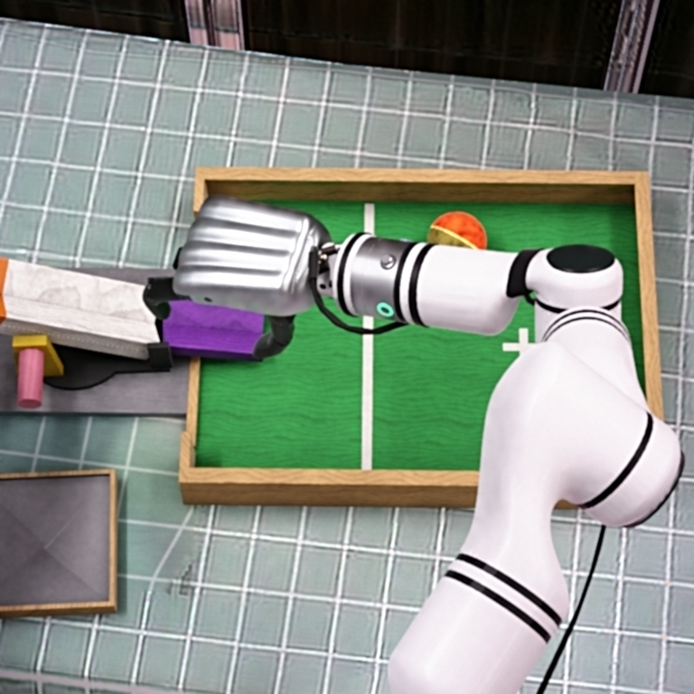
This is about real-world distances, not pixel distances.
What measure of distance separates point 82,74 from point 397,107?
0.972 ft

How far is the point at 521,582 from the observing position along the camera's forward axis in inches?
43.09

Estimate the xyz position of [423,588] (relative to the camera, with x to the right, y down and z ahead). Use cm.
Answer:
(6.3, 20.0, 165.6)

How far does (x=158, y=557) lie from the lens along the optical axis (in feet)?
5.47

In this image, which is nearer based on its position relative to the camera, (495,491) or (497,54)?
(495,491)

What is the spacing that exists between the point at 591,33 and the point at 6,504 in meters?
1.01

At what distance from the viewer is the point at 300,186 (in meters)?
1.79

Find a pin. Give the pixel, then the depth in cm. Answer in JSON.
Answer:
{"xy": [31, 400], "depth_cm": 165.7}

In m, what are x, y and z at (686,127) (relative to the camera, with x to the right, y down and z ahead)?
(0.313, -0.202, 1.849)

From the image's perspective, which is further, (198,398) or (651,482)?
(198,398)

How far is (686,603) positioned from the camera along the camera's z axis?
5.414 feet

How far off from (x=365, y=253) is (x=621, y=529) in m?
0.43

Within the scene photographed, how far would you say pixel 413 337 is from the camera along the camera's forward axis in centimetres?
175.3

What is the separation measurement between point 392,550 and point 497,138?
0.41m

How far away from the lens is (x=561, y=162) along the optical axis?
183.4 cm

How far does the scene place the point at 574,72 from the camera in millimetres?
2407

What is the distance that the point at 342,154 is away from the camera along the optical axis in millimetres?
1838
